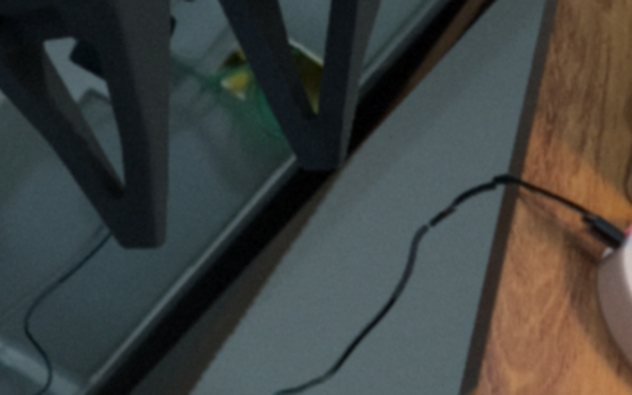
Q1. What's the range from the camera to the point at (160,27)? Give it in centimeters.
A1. 46.3 centimeters.

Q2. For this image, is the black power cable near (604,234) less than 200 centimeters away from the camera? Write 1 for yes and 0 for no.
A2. 1

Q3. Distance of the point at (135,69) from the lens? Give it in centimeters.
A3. 46.0 centimeters.

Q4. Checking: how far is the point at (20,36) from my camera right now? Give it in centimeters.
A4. 48.4 centimeters.

